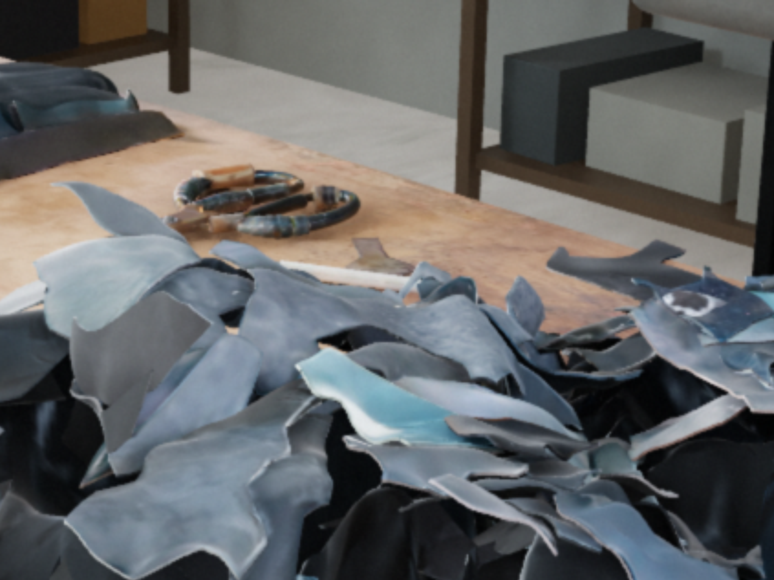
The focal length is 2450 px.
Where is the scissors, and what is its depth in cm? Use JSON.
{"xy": [194, 220], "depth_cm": 158.2}
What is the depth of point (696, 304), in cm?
118.2
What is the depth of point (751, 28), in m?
1.568
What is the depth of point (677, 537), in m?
1.014
